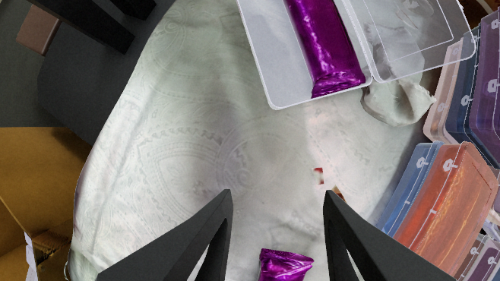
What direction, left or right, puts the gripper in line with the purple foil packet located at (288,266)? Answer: right
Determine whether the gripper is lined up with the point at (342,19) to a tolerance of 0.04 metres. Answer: no
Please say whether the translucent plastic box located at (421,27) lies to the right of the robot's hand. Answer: yes
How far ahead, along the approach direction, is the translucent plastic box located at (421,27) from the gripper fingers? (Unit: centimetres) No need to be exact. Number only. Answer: 8
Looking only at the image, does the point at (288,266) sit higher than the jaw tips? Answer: no
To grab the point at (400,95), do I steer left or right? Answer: right
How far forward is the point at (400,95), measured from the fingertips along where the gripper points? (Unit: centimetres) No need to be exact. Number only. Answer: 10
